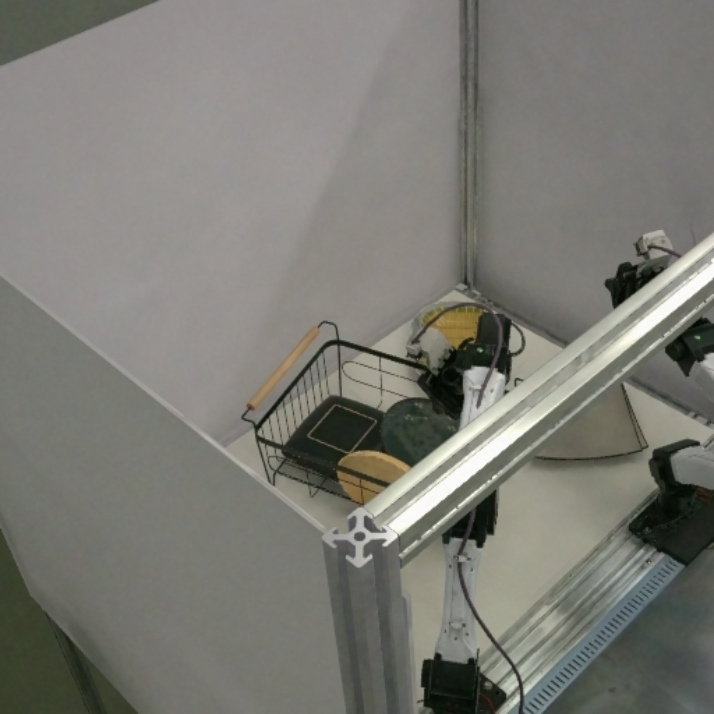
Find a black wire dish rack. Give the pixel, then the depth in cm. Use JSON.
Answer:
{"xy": [301, 345], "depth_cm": 215.5}

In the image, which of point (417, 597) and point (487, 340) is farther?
point (417, 597)

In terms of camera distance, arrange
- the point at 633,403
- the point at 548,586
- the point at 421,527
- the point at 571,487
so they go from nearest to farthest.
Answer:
the point at 421,527, the point at 548,586, the point at 571,487, the point at 633,403

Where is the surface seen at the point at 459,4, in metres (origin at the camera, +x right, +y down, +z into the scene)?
(0.205, -0.704, 2.175)

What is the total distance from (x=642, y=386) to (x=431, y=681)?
0.987m

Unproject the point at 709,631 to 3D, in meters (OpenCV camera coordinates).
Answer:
(0.593, 0.462, 1.834)

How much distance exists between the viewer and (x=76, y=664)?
222.3 centimetres

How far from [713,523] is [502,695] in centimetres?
53.5

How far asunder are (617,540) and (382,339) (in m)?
0.732

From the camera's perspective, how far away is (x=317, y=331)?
218.9 centimetres

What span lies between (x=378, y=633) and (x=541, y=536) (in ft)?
4.086

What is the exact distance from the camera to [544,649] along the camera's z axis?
1.833m

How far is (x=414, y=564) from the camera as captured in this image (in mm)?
1986

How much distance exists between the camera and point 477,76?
2270 millimetres

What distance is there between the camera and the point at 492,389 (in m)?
1.657

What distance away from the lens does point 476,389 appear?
5.410ft

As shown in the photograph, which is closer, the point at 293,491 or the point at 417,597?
the point at 417,597

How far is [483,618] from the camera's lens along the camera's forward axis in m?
1.889
